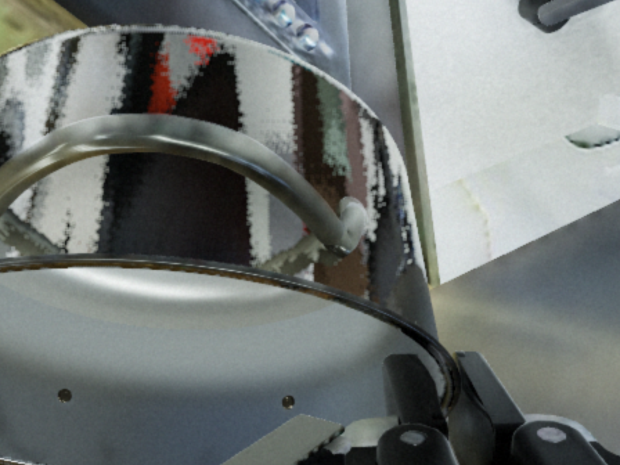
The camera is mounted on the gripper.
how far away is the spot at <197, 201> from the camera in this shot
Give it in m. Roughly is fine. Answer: It's about 0.11m away.
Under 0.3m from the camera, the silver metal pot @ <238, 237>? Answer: Yep
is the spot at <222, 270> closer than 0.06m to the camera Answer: Nope
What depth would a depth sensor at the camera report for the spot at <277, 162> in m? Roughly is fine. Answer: I'd say 0.09m.
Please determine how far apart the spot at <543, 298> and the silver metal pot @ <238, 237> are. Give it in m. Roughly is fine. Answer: Roughly 0.21m in a straight line.
